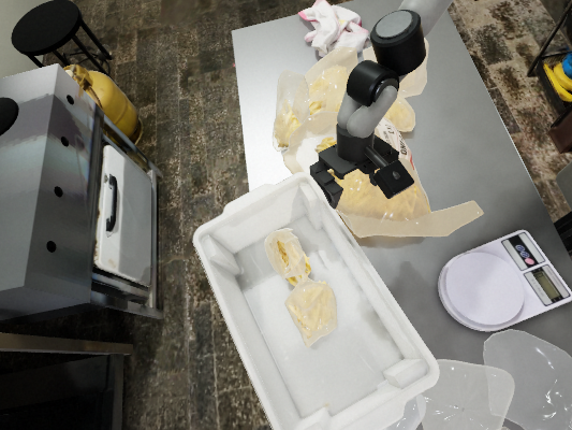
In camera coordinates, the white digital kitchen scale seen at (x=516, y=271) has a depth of 692 mm.
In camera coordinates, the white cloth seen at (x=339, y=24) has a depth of 1013 mm.
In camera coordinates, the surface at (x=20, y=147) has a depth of 1135 mm.
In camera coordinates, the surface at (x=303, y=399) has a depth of 684 mm.
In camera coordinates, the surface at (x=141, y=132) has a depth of 2170 mm.
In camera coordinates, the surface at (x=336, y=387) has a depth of 682 mm.
